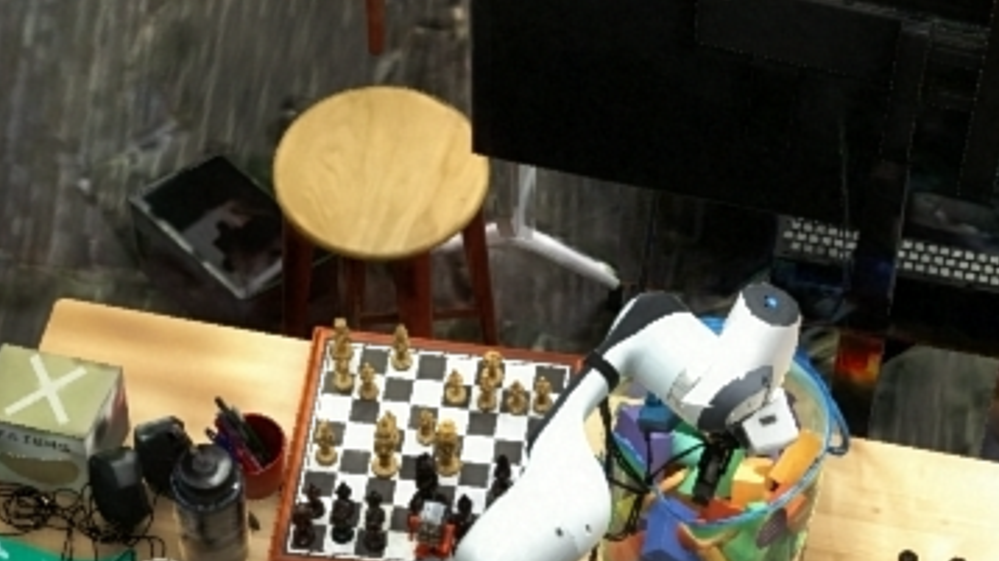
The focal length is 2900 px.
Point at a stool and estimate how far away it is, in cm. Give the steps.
Pixel: (375, 180)
Endpoints: (282, 224), (482, 213)
Size in the image = √((482 - 282)² + (224 - 213)²) = 200 px
Actual size ≈ 31.5 cm
Distance = focal length · actual size / size in the image = 2900 · 31.5 / 200 = 456.8 cm
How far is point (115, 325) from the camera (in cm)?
394.7
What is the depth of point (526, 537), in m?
3.094
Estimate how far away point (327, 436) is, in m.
3.767
